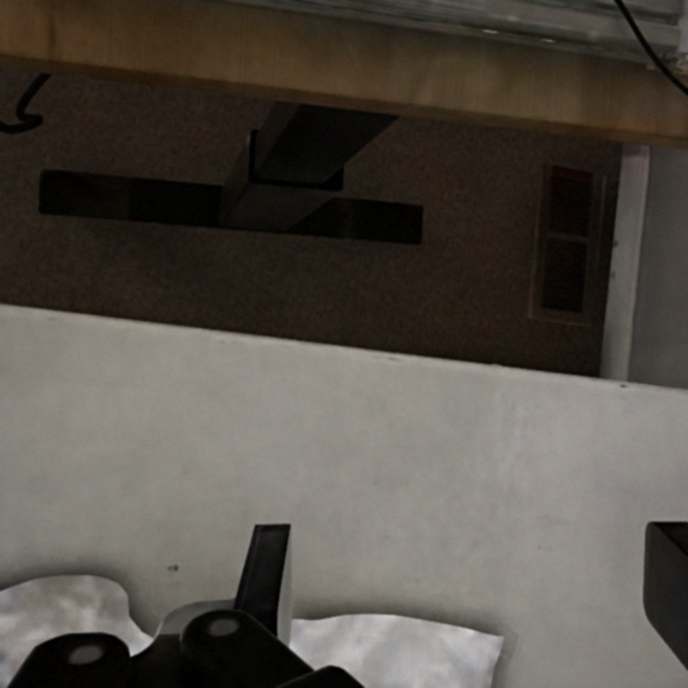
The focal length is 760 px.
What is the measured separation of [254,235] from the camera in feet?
4.435

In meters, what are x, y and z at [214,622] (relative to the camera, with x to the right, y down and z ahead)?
(-0.019, 0.041, 0.111)

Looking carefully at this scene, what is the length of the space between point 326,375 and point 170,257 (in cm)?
109.0

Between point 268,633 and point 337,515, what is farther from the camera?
point 337,515

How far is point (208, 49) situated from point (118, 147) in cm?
86.6

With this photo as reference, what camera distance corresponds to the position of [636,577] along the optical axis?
0.311 metres

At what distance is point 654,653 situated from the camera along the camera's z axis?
12.31 inches

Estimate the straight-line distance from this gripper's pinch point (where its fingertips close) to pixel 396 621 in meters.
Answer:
0.126

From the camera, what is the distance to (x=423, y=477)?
0.946 ft

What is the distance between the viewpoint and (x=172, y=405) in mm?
266

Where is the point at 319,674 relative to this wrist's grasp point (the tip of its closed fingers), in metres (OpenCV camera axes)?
(-0.028, -0.006, -0.074)

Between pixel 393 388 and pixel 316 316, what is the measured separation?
3.601 feet

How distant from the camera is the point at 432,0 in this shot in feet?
1.615

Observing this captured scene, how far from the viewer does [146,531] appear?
26.3 centimetres

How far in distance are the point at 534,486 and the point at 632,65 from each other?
407mm

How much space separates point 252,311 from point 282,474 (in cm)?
109.0

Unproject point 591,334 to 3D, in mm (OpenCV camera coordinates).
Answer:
(495, -18, 1516)

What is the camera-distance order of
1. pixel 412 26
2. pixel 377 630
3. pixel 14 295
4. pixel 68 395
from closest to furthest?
1. pixel 68 395
2. pixel 377 630
3. pixel 412 26
4. pixel 14 295

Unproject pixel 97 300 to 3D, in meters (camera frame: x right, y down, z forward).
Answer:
(-0.419, -0.074, 1.286)

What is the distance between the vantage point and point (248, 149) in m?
0.872

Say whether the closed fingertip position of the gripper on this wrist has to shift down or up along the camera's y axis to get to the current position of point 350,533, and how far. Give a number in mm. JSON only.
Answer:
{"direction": "down", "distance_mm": 25}

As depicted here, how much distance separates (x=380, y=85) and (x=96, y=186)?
79.7cm

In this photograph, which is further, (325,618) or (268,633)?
(325,618)

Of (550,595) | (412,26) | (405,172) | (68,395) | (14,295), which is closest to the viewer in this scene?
(68,395)

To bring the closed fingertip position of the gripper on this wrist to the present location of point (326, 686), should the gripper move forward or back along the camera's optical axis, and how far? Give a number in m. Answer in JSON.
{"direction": "back", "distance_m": 0.077}

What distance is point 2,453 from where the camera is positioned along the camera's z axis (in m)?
0.252

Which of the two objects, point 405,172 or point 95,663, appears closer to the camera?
point 95,663
